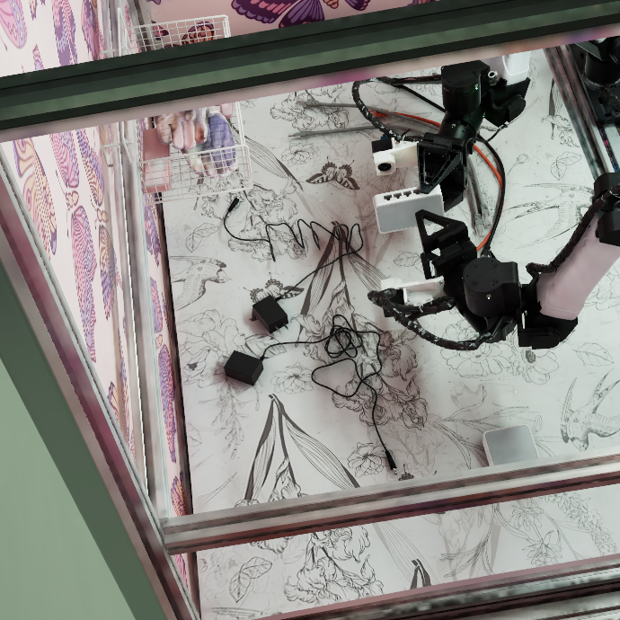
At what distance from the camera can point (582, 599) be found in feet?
5.541

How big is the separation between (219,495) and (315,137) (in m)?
0.698

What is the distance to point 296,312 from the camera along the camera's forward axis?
1.940 meters

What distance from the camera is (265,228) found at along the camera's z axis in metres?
1.983

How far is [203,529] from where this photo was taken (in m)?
1.300

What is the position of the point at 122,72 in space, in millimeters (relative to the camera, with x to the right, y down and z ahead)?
(-119, -151, 793)

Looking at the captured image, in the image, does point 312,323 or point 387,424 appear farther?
point 312,323

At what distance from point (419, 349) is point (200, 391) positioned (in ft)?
1.094

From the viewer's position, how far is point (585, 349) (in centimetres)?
185.6

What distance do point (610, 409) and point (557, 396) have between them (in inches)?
2.98

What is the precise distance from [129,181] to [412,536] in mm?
609

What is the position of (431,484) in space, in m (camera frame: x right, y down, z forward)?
(0.127, 0.182, 1.308)

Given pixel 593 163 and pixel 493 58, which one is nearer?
pixel 493 58

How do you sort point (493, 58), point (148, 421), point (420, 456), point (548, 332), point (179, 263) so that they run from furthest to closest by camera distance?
point (179, 263)
point (493, 58)
point (420, 456)
point (548, 332)
point (148, 421)

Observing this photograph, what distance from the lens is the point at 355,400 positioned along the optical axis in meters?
1.837

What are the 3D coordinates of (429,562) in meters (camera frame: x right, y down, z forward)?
(0.159, 0.337, 1.678)

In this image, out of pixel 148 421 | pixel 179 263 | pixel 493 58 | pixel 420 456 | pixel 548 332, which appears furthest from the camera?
pixel 179 263

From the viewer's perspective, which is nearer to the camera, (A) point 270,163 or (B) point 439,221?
(B) point 439,221

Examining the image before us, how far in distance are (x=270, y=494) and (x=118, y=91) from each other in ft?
3.472

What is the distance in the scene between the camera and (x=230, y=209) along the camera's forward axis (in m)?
2.068

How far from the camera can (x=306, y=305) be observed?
76.60 inches

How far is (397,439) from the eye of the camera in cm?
179.2

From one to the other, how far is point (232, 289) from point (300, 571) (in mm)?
496
